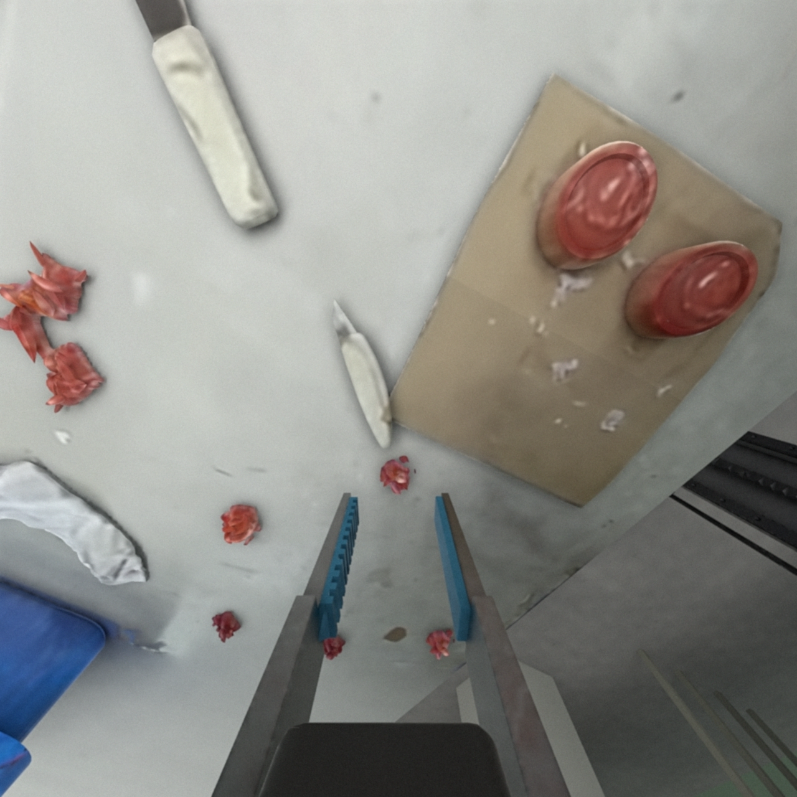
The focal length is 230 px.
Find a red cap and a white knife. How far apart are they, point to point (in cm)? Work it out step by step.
Red cap: pixel (589, 223), depth ~ 9.5 cm
White knife: pixel (225, 135), depth ~ 9.4 cm
Offset in the image plane ~ 15.4 cm
Depth offset = 9.5 - 9.4 = 0.1 cm
Straight-line distance = sqrt(offset in the image plane**2 + depth offset**2) = sqrt(15.4**2 + 0.1**2) = 15.4 cm
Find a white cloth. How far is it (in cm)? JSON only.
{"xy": [57, 515], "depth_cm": 14.6}
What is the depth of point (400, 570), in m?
0.174
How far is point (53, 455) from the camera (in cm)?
14.7
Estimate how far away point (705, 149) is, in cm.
10.2
